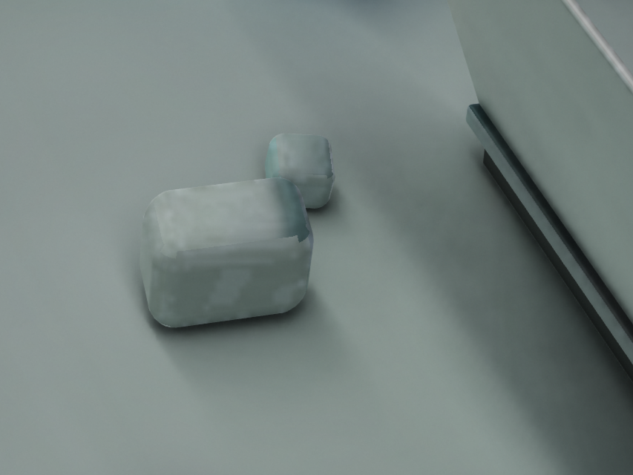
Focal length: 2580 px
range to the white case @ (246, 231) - 109.8 centimeters
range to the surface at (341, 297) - 115.3 centimeters
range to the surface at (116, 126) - 122.1 centimeters
